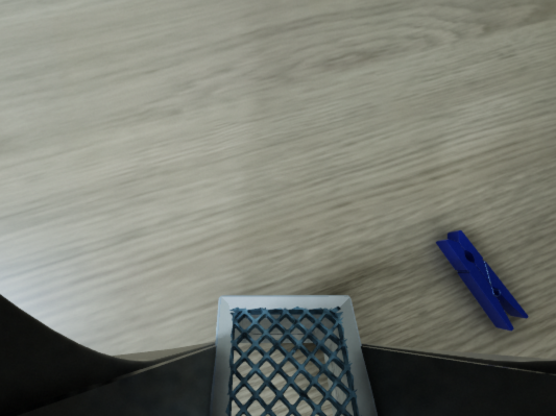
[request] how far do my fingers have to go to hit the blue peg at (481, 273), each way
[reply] Relative to the gripper's fingertips, the blue peg at (481, 273) is positioned 9.1 cm right, 0.6 cm up and 3.8 cm forward.
